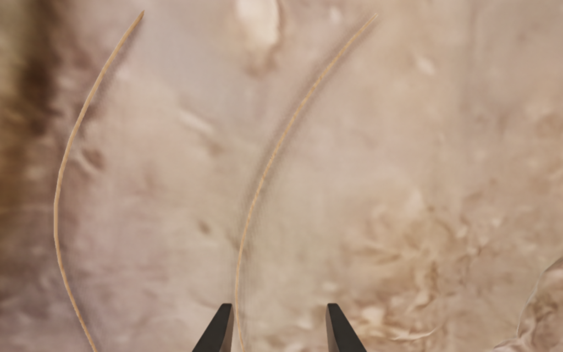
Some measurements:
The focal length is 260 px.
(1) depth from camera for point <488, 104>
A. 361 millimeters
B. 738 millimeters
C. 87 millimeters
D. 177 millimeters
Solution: D.
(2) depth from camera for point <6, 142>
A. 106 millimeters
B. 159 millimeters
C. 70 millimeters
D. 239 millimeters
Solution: B.
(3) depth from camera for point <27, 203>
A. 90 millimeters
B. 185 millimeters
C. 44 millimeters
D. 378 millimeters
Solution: B.
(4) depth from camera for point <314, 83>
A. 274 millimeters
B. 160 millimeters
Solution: B.
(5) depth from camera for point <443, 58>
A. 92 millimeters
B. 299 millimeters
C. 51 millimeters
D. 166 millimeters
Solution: D.
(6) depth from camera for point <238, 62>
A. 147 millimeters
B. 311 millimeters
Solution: A.
